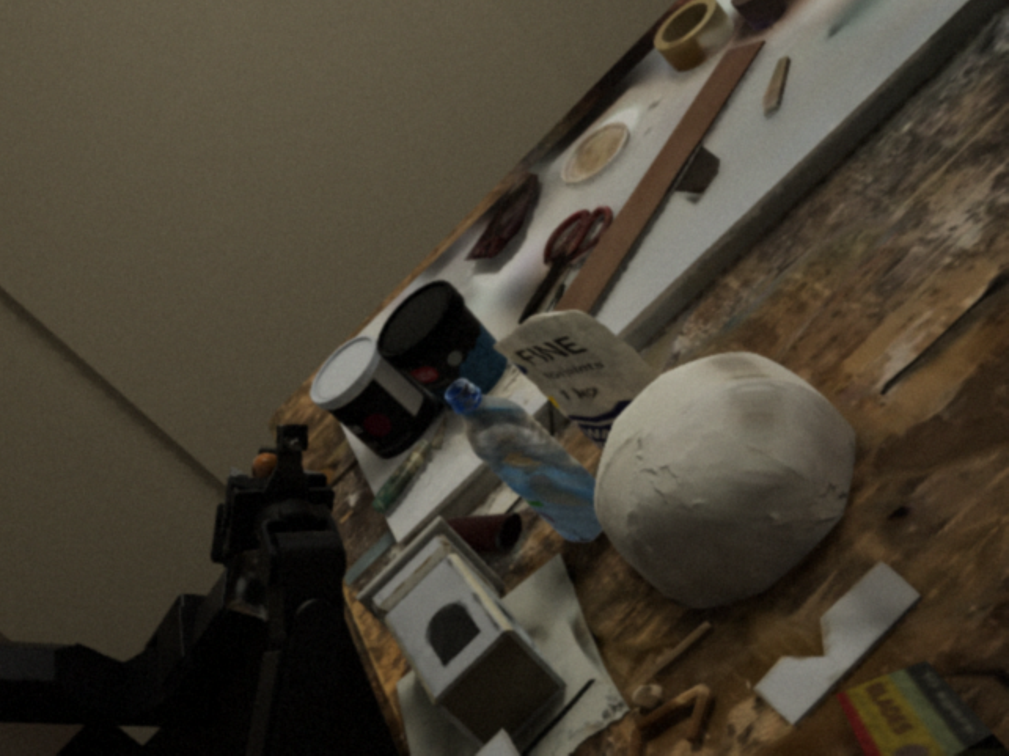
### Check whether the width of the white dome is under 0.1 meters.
Nope

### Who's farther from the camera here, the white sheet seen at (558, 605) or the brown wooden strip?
brown wooden strip

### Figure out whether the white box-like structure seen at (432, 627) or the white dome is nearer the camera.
white dome

